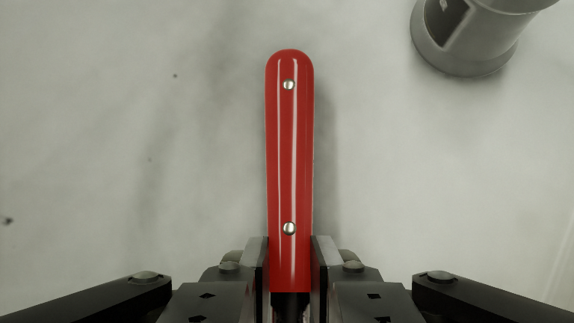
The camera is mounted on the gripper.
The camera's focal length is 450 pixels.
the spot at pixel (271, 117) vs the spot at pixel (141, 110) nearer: The spot at pixel (271, 117).
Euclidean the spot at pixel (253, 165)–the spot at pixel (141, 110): 51 millimetres.
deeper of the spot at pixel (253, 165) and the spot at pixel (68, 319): The spot at pixel (253, 165).
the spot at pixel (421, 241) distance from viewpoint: 167 millimetres.
